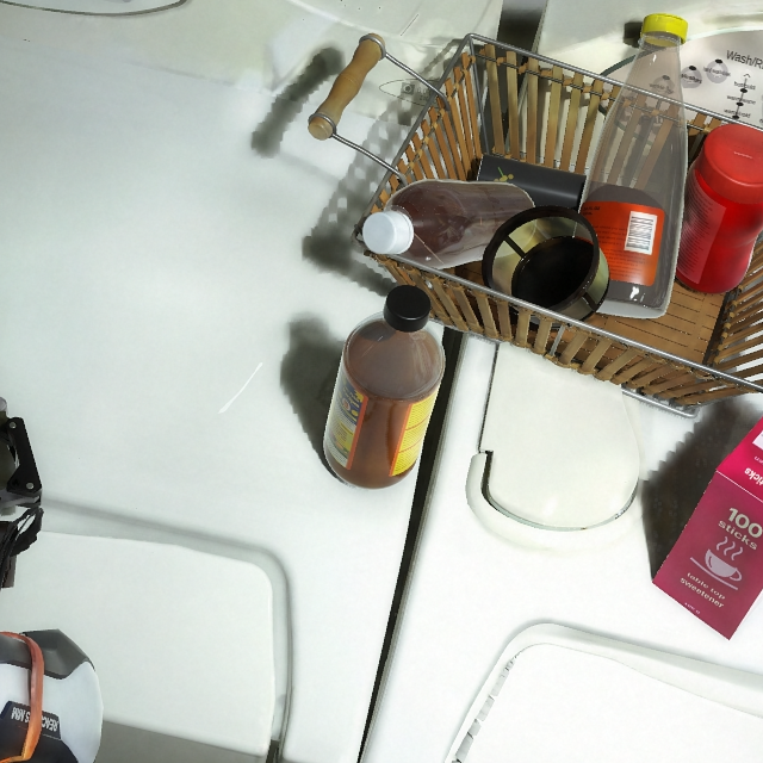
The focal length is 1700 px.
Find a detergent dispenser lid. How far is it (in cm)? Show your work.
Pixel: (539, 421)
Endpoints: (483, 428), (638, 456)
Size in the image = √((638 - 483)² + (456 - 428)²) = 158 px
Actual size ≈ 11.7 cm
Depth = focal length × actual size / size in the image = 1700 × 11.7 / 158 = 125.9 cm
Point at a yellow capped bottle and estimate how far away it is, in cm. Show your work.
Pixel: (613, 199)
Endpoints: (618, 315), (653, 16)
Size in the image = √((653 - 618)² + (315 - 16)²) = 301 px
Actual size ≈ 23.9 cm
Depth = focal length × actual size / size in the image = 1700 × 23.9 / 301 = 135.0 cm
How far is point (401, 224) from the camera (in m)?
1.216
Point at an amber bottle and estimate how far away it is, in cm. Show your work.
Pixel: (399, 389)
Endpoints: (333, 390), (430, 415)
Size in the image = √((430 - 333)² + (415 - 390)²) = 100 px
Actual size ≈ 6.9 cm
Depth = focal length × actual size / size in the image = 1700 × 6.9 / 100 = 117.3 cm
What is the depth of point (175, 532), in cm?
122.1
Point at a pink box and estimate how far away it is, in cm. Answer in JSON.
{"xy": [738, 551], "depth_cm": 113.9}
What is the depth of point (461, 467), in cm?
125.8
